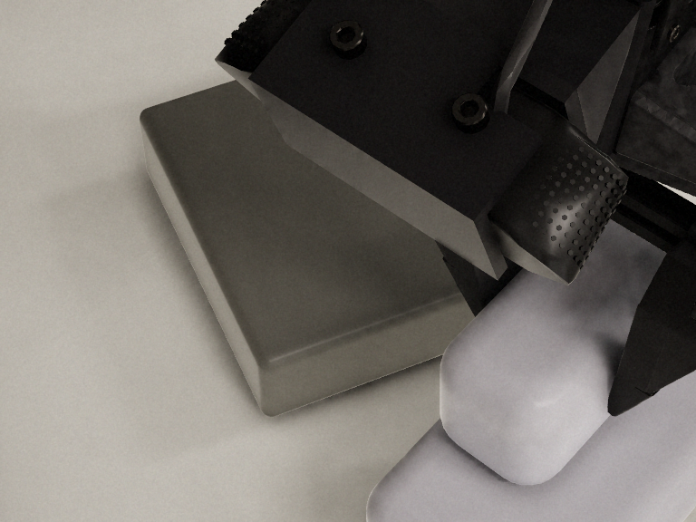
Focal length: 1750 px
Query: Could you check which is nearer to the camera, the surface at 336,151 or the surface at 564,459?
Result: The surface at 336,151 is in front.
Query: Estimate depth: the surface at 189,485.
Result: It's roughly 22.5 inches from the lens.
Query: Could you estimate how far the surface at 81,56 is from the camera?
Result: Depth: 26.9 inches.
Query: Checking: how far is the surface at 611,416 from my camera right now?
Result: About 19.7 inches.
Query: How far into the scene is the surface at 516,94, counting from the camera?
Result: Somewhere near 12.9 inches.
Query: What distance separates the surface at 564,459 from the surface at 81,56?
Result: Roughly 11.5 inches.
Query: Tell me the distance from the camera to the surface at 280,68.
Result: 13.3 inches, roughly.
